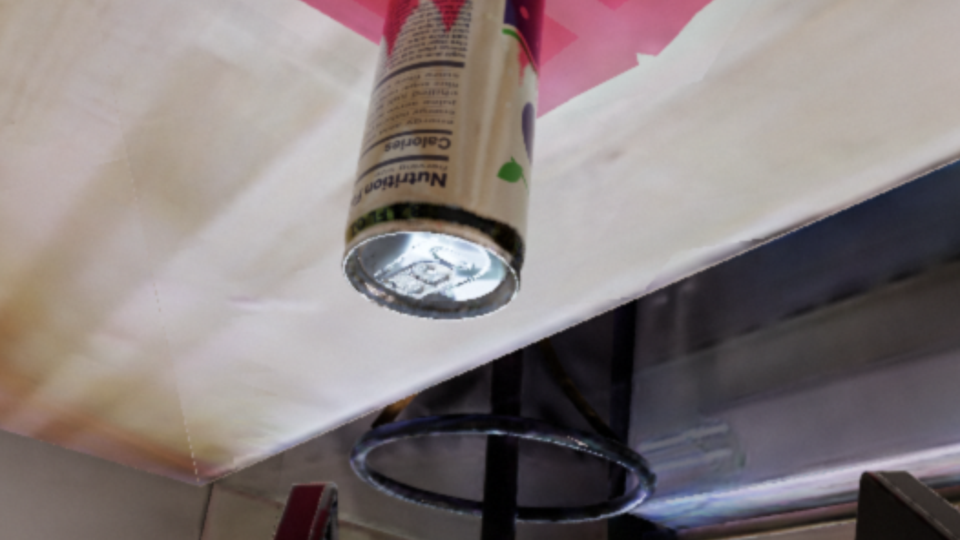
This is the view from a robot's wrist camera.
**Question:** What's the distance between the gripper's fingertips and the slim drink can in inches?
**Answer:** The slim drink can lies roughly 4.9 inches from the fingertips.

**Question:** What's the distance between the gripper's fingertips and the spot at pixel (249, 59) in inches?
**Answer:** The spot at pixel (249, 59) lies roughly 11.5 inches from the fingertips.

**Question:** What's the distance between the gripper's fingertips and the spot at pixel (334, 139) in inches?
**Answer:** The spot at pixel (334, 139) lies roughly 12.2 inches from the fingertips.

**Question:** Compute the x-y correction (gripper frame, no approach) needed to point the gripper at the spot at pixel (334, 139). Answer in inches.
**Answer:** The alignment correction needed for the spot at pixel (334, 139) in the gripper's own frame is 2.8 inches left and 1.9 inches up.

